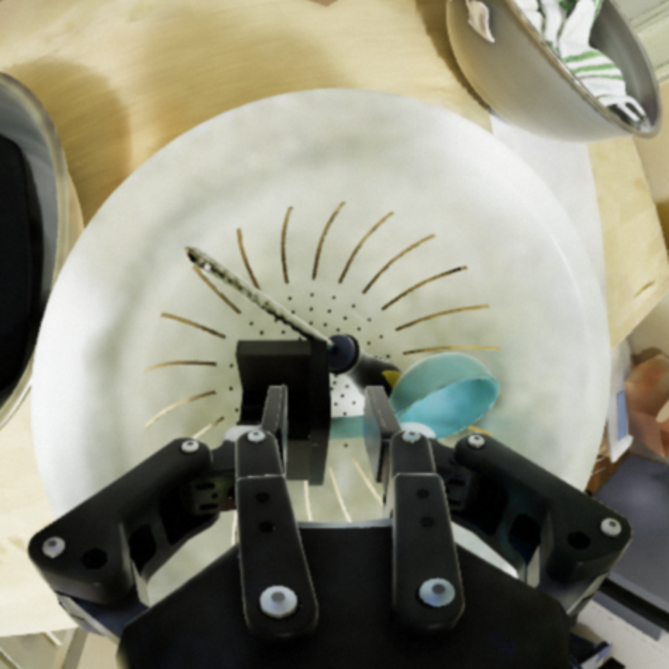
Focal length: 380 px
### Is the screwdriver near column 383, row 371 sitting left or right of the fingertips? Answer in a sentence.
Measured against the claw, the screwdriver near column 383, row 371 lies right.

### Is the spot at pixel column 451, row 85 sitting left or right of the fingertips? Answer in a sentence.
Measured against the claw, the spot at pixel column 451, row 85 lies right.

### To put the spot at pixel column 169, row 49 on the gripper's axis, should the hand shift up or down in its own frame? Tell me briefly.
You'd move up.

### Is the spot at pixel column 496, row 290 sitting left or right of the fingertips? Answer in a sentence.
Measured against the claw, the spot at pixel column 496, row 290 lies right.

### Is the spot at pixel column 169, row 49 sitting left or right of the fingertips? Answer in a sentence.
Measured against the claw, the spot at pixel column 169, row 49 lies left.

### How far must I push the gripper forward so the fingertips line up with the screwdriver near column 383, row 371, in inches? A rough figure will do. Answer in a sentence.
The fingertips would come level with the screwdriver near column 383, row 371 after a forward move of 3 inches.

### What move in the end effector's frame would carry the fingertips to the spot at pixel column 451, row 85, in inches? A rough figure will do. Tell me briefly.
Shift 5 inches right, 9 inches up and 9 inches forward.

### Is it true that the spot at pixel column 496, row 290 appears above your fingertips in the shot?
Yes.

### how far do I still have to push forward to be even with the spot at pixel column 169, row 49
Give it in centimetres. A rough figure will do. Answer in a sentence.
In the pointing direction, the distance still to close between the jaws and the spot at pixel column 169, row 49 is 16 centimetres.

